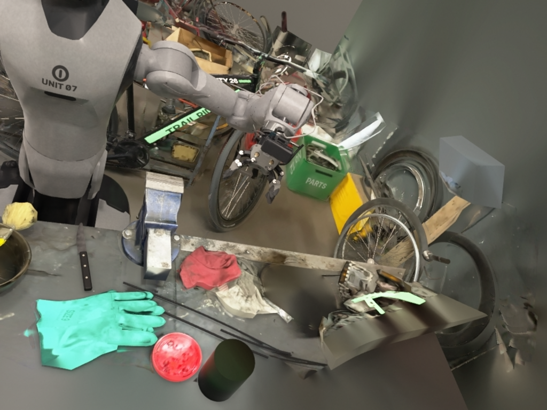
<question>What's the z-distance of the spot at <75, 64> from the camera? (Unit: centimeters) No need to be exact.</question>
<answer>96</answer>
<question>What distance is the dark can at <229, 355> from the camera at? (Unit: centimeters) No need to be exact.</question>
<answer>88</answer>
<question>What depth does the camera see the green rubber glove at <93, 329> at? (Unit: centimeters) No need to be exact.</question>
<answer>89</answer>
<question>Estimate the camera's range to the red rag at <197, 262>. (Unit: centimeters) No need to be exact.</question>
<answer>111</answer>
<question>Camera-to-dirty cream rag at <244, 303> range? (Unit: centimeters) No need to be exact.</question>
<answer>108</answer>
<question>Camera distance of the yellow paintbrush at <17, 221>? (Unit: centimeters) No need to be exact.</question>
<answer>92</answer>
